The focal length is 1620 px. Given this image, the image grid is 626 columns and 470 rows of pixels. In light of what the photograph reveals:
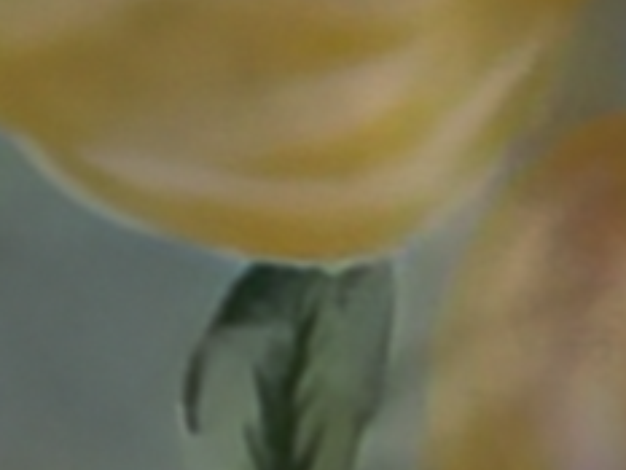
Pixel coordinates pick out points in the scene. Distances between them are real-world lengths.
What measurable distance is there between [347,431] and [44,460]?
3.5cm

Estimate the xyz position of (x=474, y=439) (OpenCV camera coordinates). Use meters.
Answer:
(0.018, 0.023, 0.184)

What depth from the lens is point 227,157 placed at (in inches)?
7.80

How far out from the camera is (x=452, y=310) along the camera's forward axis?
189 mm

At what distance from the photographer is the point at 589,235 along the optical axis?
19.0cm

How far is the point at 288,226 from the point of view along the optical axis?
0.195 metres

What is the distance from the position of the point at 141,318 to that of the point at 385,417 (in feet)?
0.103

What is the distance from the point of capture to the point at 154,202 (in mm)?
197

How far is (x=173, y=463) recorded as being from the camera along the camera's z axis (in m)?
0.188

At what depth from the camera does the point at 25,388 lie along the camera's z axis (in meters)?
0.192

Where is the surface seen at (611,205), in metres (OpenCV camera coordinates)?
(0.035, -0.004, 0.190)

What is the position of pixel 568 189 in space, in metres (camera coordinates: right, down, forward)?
(0.030, -0.006, 0.192)

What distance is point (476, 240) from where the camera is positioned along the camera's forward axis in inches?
7.53

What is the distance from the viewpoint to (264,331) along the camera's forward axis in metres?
0.191

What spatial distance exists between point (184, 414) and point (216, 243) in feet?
0.069
